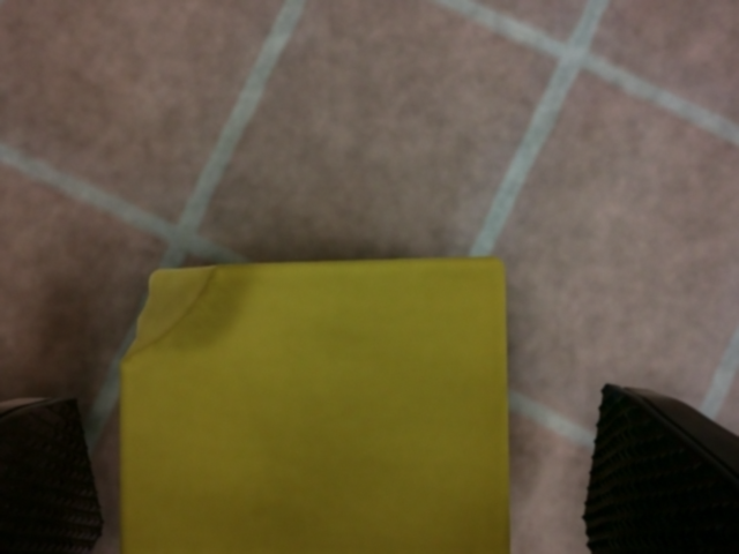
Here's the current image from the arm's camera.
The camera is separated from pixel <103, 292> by 9.0 cm.
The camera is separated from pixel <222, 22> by 9.1 cm.
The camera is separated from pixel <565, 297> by 9.1 cm.
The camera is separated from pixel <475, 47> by 9.1 cm.
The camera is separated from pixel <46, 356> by 9.0 cm.
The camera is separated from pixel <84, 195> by 9.1 cm.
